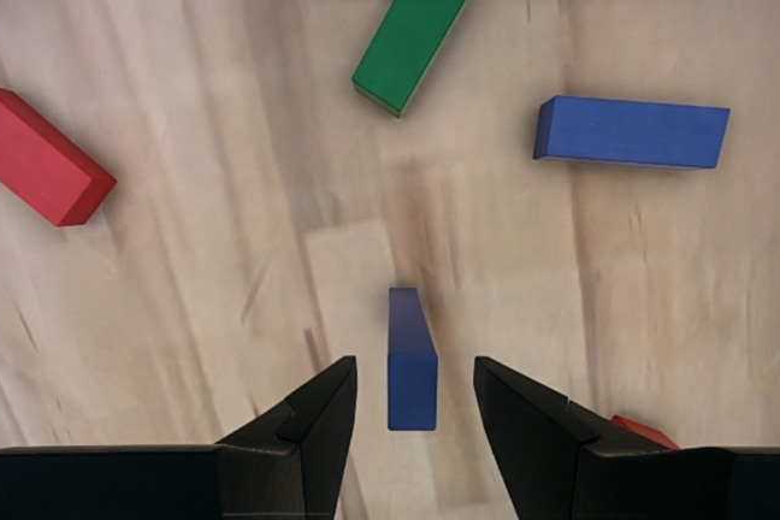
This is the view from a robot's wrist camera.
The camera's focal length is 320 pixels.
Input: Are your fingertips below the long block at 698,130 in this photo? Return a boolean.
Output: true
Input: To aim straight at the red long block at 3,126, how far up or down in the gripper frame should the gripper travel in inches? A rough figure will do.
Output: 3 inches up
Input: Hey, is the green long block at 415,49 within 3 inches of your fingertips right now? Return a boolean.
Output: false
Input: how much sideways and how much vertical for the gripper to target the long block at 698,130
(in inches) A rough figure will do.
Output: 5 inches to the right, 3 inches up
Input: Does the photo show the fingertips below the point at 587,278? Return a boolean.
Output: true
